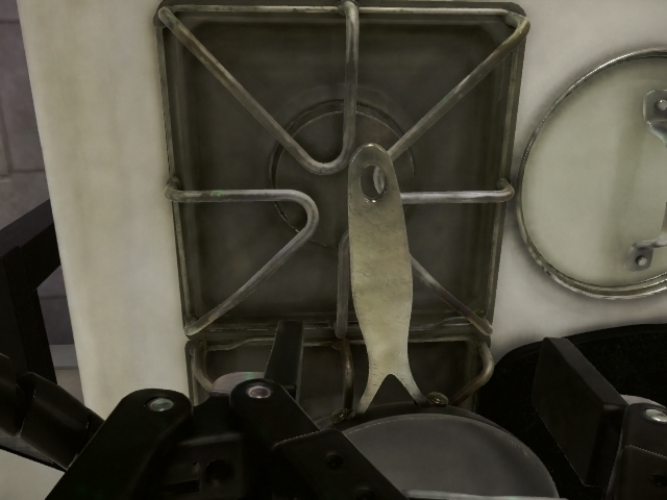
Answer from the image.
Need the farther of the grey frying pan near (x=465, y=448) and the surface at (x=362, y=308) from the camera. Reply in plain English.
The grey frying pan near (x=465, y=448), by depth.
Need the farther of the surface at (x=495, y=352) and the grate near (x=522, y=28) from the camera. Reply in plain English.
The surface at (x=495, y=352), by depth.
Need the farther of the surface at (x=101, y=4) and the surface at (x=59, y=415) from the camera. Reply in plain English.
The surface at (x=101, y=4), by depth.
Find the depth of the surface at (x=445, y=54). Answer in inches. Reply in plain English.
14.3in, roughly.
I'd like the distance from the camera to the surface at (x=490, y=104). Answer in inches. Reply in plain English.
14.7in from the camera.
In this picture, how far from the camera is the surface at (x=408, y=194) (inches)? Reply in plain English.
13.3in or so.
